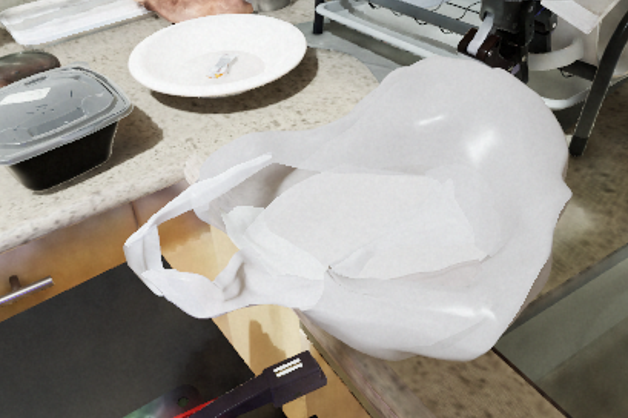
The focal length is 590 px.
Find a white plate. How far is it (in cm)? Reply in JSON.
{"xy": [264, 43], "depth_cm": 79.7}
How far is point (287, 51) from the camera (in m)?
0.74
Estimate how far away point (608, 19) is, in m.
0.60
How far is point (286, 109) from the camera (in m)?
0.70
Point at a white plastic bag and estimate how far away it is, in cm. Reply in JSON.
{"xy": [373, 199], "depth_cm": 55.4}
